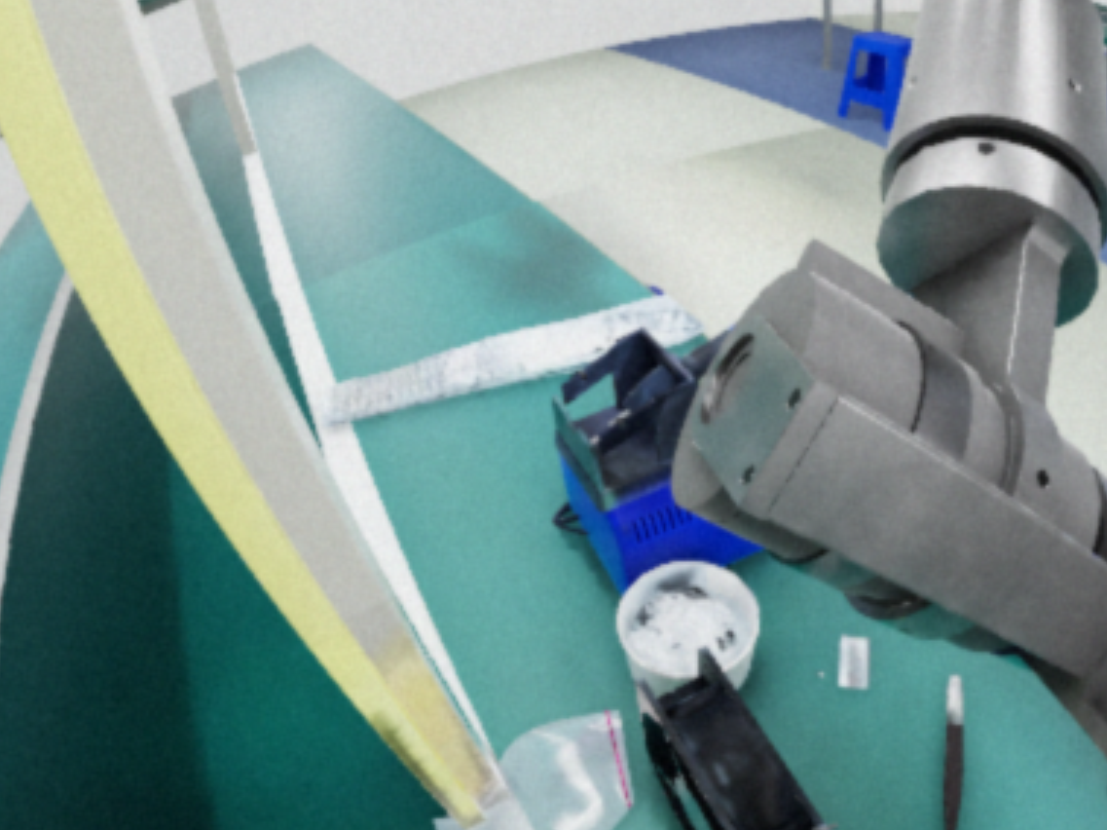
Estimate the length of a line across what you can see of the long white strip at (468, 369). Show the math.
Real span: about 39.1 cm
Opposite edges: (321, 405), (692, 315)
Span in pixels = sqrt((692 - 321)^2 + (405 - 315)^2) = 382 px
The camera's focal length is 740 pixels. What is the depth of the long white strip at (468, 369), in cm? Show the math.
Depth = focal length * real span / span in pixels = 740 * 39.1 / 382 = 75.7 cm
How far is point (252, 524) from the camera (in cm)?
20.9
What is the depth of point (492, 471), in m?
0.630
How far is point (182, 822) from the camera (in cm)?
43.0
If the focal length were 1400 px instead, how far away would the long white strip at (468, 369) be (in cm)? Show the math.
Depth = focal length * real span / span in pixels = 1400 * 39.1 / 382 = 143.3 cm
